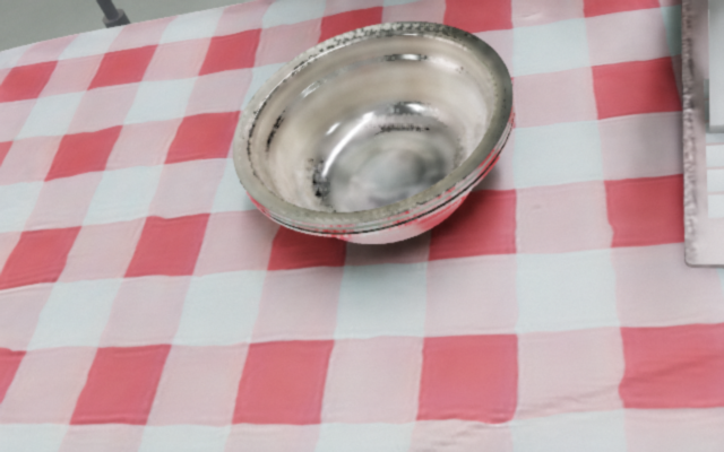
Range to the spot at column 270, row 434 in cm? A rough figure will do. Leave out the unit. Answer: 32
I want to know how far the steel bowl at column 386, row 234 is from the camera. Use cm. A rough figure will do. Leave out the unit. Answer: 35
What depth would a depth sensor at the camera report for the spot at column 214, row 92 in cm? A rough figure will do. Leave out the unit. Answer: 48
